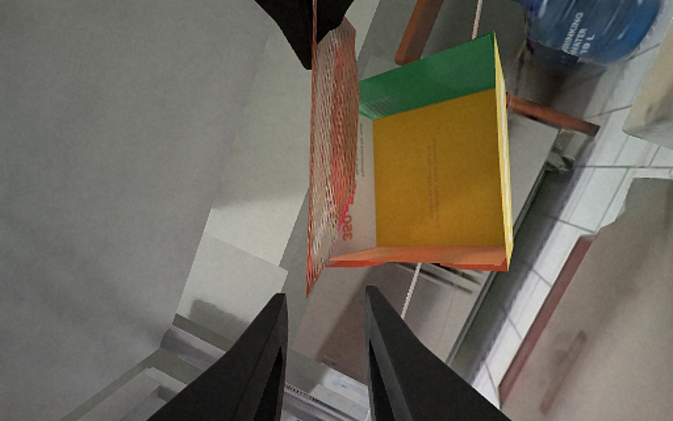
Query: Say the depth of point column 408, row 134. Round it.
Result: roughly 24 centimeters
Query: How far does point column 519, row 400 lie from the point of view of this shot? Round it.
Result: roughly 32 centimeters
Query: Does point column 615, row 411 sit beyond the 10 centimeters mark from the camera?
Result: yes
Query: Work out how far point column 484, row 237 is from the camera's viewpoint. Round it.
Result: roughly 21 centimeters
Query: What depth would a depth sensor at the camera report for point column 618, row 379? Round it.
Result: roughly 21 centimeters
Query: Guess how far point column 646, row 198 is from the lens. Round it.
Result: roughly 27 centimeters
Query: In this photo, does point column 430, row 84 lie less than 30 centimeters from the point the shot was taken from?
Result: yes
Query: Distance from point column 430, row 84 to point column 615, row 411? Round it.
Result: roughly 20 centimeters
